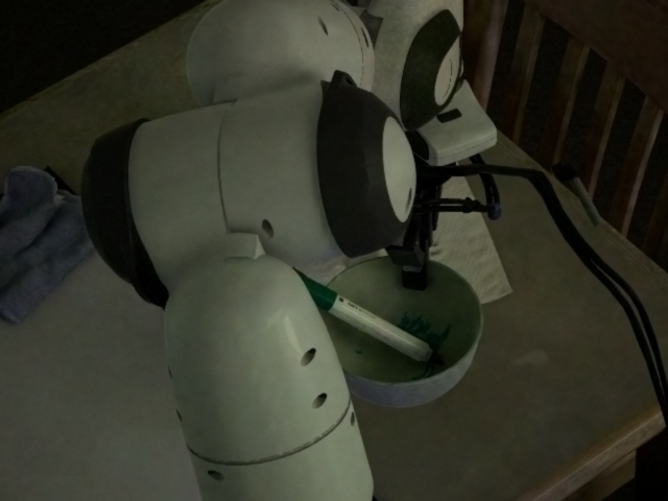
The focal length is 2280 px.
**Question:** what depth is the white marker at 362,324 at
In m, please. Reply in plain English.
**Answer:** The white marker at 362,324 appears at a camera distance of 2.03 metres.

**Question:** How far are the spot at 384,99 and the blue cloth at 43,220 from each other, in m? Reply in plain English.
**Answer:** From the spot at 384,99 to the blue cloth at 43,220 it is 0.63 metres.

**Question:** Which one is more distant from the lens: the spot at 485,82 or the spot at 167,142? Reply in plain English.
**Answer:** For the spot at 485,82 versus the spot at 167,142, the deeper object is the spot at 485,82.

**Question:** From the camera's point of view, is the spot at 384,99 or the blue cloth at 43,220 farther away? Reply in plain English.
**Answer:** Of the blue cloth at 43,220 and the spot at 384,99, the one farther from the camera is the blue cloth at 43,220.

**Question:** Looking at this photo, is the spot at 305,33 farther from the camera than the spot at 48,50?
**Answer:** no

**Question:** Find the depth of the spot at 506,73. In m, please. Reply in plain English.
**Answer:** The distance from the camera to the spot at 506,73 is 3.55 metres.

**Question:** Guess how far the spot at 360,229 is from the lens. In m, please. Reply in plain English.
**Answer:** The scene depth at the spot at 360,229 is 1.42 metres.

